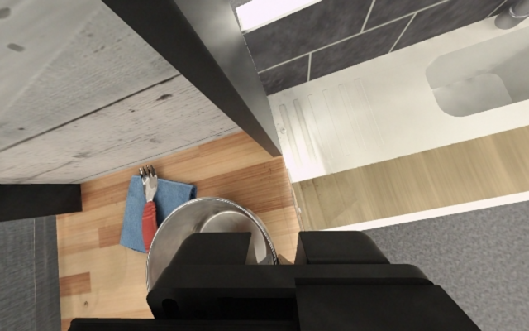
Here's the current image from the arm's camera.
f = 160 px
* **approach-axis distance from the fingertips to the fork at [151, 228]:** 5.9 centimeters
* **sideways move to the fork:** left 15.6 centimeters
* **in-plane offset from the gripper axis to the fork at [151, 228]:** left 15.6 centimeters; down 2.4 centimeters
